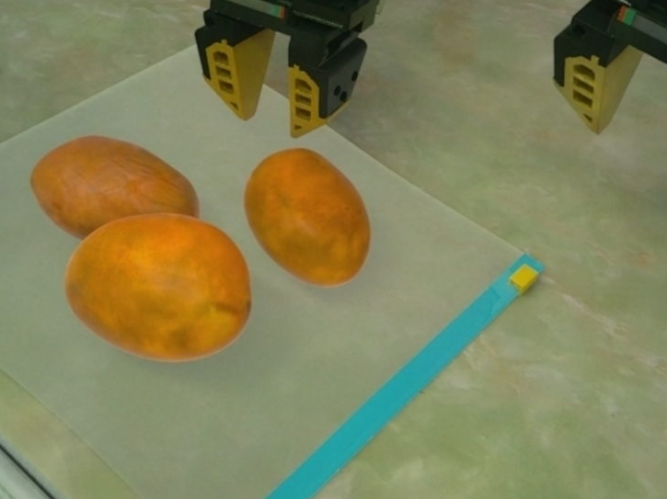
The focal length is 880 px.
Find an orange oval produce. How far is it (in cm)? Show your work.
Position in the image: (305, 208)
Edges: (256, 165), (360, 270)
Apparent span = √((360 − 256)² + (270 − 165)²) = 148 px
Real span ≈ 8.3 cm
Depth = focal length × real span ÷ apparent span = 880 × 8.3 ÷ 148 = 49.4 cm
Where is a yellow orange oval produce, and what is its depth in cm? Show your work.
Position in the image: (136, 295)
Edges: (64, 287), (251, 287)
Apparent span = 251 − 64 = 187 px
Real span ≈ 9.3 cm
Depth = focal length × real span ÷ apparent span = 880 × 9.3 ÷ 187 = 43.8 cm
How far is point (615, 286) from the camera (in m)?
0.517
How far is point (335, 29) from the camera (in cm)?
48.8
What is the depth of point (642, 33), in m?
0.338
